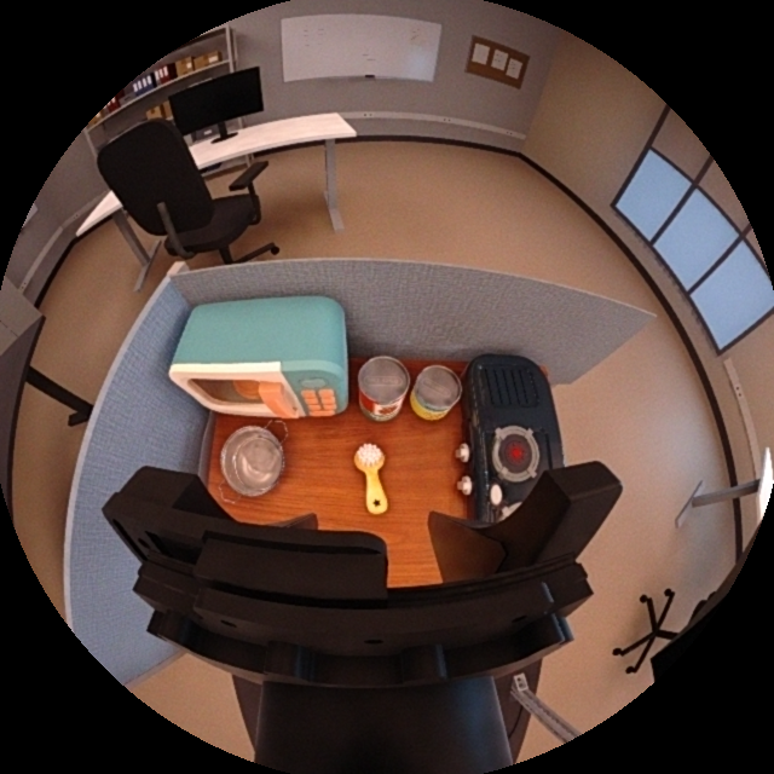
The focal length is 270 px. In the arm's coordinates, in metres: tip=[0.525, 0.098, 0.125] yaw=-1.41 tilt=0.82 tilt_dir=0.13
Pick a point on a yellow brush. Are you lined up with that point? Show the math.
Yellow brush: pixel (369, 456)
Going straight down, the gripper lands at: (368, 508)
Offset right in the image ≈ 0.002 m
Offset up in the image ≈ 0.070 m
Image right, in the arm's axes = (cos(yaw), sin(yaw)) = (cos(-1.41), sin(-1.41)) = (0.160, -0.987)
Image up, in the arm's axes = (-sin(yaw), cos(yaw)) = (0.987, 0.160)
Move = offset right * image right + offset up * image up = 0.002 * (0.160, -0.987) + 0.070 * (0.987, 0.160) = (0.069, 0.009) m
Target = tip + move = (0.525, 0.098) + (0.069, 0.009) = (0.594, 0.107) m
Length of the move = sqrt(0.069^2 + 0.009^2) = 0.070 m
Lined up (within 0.02 m)? 0.070 >= 0.02, so no
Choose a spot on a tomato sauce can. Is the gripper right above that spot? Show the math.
Tomato sauce can: pixel (367, 405)
Going straight down, the gripper lands at: (368, 508)
Offset right in the image ≈ -0.001 m
Offset up in the image ≈ 0.136 m
Image right, in the arm's axes = (cos(yaw), sin(yaw)) = (cos(-1.41), sin(-1.41)) = (0.160, -0.987)
Image up, in the arm's axes = (-sin(yaw), cos(yaw)) = (0.987, 0.160)
Move = offset right * image right + offset up * image up = -0.001 * (0.160, -0.987) + 0.136 * (0.987, 0.160) = (0.134, 0.023) m
Target = tip + move = (0.525, 0.098) + (0.134, 0.023) = (0.659, 0.121) m
Length of the move = sqrt(0.134^2 + 0.023^2) = 0.136 m
Lined up (within 0.02 m)? 0.136 >= 0.02, so no
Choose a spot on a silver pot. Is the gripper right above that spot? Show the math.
Silver pot: pixel (240, 466)
Going straight down, the gripper lands at: (368, 508)
Offset right in the image ≈ -0.194 m
Offset up in the image ≈ 0.053 m
Image right, in the arm's axes = (cos(yaw), sin(yaw)) = (cos(-1.41), sin(-1.41)) = (0.160, -0.987)
Image up, in the arm's axes = (-sin(yaw), cos(yaw)) = (0.987, 0.160)
Move = offset right * image right + offset up * image up = -0.194 * (0.160, -0.987) + 0.053 * (0.987, 0.160) = (0.021, 0.200) m
Target = tip + move = (0.525, 0.098) + (0.021, 0.200) = (0.546, 0.298) m
Length of the move = sqrt(0.021^2 + 0.200^2) = 0.201 m
Lined up (within 0.02 m)? 0.201 >= 0.02, so no
